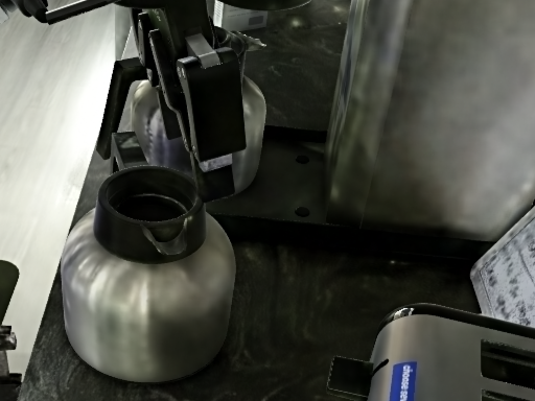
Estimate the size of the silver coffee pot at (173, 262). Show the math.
True size ≈ 20.2 cm
Opposite edges: (130, 383), (163, 167)
Size in the image = √((163 - 130)² + (383 - 167)²) = 219 px
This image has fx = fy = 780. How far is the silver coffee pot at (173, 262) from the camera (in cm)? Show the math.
Depth = focal length × true size / size in the image = 780 × 20.2 / 219 = 71.9 cm
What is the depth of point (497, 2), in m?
0.700
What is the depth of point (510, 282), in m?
0.806
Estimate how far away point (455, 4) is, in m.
0.705
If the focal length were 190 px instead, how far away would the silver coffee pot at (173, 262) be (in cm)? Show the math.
Depth = focal length × true size / size in the image = 190 × 20.2 / 219 = 17.5 cm
